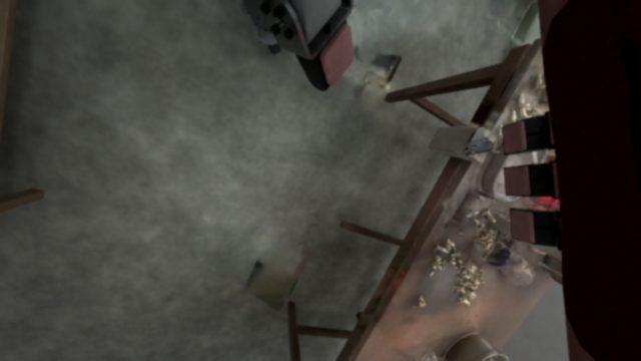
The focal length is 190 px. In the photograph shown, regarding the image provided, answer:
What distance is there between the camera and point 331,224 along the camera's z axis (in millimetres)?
1469

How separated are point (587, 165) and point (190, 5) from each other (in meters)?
1.425

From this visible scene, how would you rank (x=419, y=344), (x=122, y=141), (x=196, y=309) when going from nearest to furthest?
(x=419, y=344), (x=122, y=141), (x=196, y=309)

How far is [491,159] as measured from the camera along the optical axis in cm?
58.9

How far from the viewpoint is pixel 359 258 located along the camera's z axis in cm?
162.3

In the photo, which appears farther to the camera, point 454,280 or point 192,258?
point 192,258

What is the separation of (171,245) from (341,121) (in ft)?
4.473

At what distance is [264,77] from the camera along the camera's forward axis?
110.1 centimetres

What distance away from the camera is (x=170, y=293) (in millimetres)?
1339

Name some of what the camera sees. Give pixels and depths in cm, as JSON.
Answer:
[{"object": "dark grey tapered handle", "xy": [472, 149], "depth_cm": 50.2}, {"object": "black rag", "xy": [501, 250], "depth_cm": 68.9}]

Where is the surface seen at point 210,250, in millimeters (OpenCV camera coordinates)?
(-750, 476, 1316)

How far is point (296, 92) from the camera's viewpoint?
116.0 cm

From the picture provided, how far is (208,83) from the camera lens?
1.050 meters

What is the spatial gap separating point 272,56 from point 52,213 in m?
1.488

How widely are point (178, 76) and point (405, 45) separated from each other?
133.8 centimetres

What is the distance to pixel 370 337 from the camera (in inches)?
27.40

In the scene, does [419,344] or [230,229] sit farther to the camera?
[230,229]

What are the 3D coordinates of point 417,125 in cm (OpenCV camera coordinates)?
(70.3, -39.7, 139.9)
